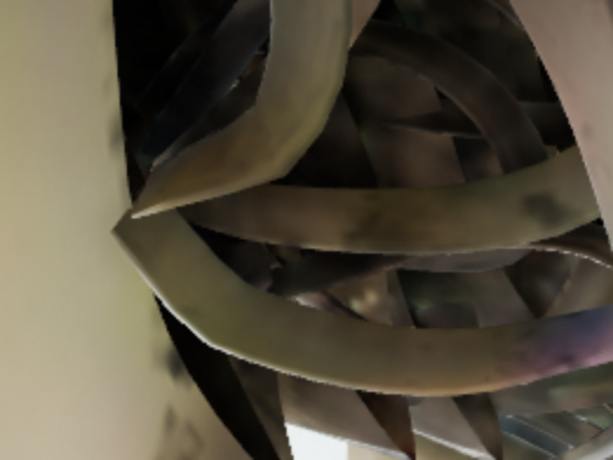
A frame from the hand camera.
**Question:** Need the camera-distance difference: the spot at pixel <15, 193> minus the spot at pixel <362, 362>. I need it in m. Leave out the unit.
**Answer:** -0.049

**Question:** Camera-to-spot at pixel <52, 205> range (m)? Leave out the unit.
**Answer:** 0.267

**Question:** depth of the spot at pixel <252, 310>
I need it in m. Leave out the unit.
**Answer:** 0.301

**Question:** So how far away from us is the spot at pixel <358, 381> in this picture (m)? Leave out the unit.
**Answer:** 0.313

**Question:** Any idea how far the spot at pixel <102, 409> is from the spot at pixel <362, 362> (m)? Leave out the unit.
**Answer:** 0.064

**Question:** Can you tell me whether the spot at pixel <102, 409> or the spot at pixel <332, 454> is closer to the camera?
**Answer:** spot at pixel <102, 409>

